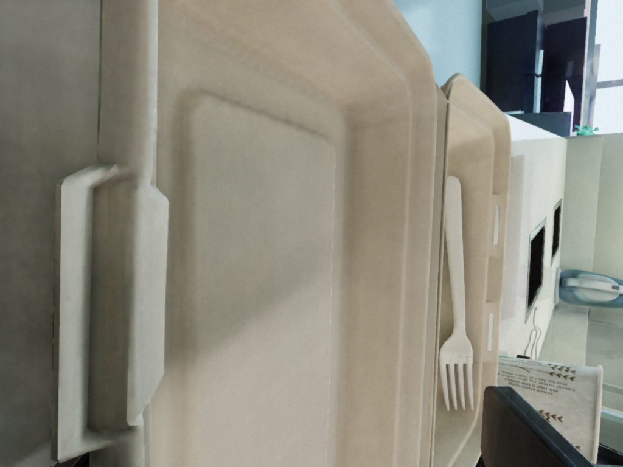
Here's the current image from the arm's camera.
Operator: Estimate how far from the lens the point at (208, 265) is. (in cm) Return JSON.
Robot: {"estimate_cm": 9.2}
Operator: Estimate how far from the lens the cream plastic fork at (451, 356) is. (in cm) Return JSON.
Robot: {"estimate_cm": 28.8}
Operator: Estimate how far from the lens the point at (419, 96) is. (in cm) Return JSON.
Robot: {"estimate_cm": 15.8}
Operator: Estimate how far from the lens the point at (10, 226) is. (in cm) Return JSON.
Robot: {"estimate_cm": 8.3}
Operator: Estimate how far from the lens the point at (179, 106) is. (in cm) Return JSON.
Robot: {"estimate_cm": 8.5}
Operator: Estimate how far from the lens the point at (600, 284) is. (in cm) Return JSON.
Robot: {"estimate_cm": 124.4}
